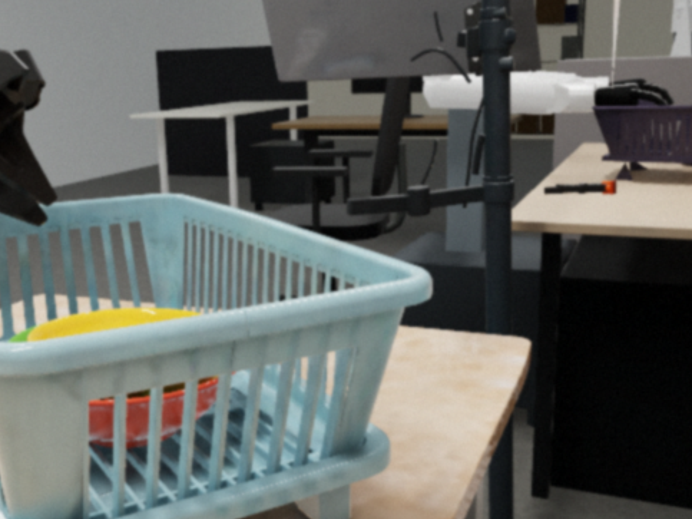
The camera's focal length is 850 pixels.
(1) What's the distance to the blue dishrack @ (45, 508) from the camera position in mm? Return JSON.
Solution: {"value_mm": 456}
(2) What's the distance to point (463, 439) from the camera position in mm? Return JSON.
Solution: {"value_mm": 734}
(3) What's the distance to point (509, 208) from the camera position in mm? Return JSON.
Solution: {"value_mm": 1485}
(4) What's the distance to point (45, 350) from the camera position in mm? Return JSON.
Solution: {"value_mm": 389}
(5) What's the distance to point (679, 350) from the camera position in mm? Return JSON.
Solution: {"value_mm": 1996}
